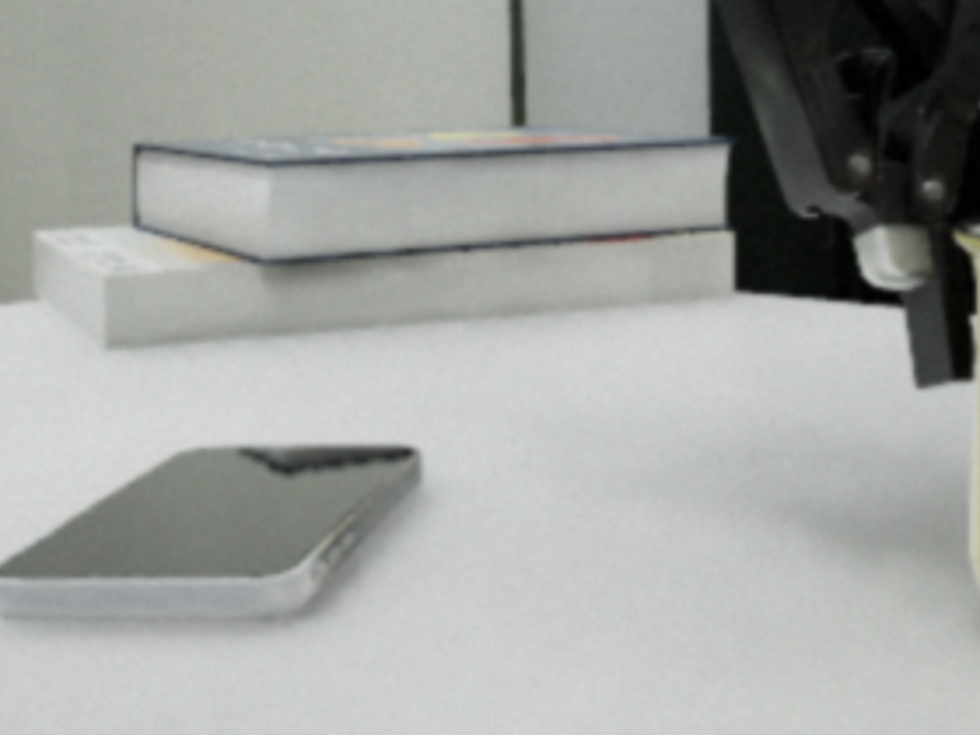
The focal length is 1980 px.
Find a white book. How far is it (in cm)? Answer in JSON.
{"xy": [201, 288], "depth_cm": 84.2}
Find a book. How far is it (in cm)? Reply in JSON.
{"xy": [351, 208], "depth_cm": 86.7}
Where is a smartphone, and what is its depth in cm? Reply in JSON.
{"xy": [190, 544], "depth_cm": 47.1}
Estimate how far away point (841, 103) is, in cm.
44.9
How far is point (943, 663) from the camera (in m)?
0.411
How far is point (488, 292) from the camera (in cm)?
90.2
